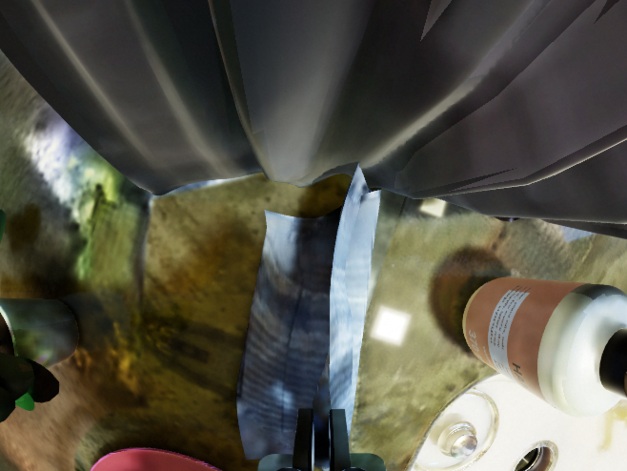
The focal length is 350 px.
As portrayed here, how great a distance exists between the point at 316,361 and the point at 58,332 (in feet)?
0.63

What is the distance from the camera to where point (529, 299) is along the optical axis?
15.6 centimetres

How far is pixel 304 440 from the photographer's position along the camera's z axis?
4.45 inches

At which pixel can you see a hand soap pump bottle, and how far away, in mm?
(562,349), 115 mm

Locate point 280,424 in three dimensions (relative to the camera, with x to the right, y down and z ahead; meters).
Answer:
(-0.024, 0.135, 0.222)

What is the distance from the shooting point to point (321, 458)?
0.401ft

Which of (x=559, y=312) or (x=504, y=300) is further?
(x=504, y=300)

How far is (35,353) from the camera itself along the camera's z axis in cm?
17.2

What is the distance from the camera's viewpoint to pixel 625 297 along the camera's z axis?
0.11 metres

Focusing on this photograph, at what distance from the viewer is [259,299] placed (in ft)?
0.76

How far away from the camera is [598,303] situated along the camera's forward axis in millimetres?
113

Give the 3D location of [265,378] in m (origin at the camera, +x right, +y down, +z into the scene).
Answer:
(-0.033, 0.098, 0.222)

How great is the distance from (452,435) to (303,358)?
12.85 inches

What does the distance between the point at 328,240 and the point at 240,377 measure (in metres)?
0.11

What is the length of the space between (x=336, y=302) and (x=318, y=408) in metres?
0.07

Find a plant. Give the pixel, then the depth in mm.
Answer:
(7, 367), 106 mm

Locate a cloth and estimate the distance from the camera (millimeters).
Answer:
[289, 349], 220 millimeters

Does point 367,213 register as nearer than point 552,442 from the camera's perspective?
Yes

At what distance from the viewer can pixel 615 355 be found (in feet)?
0.32
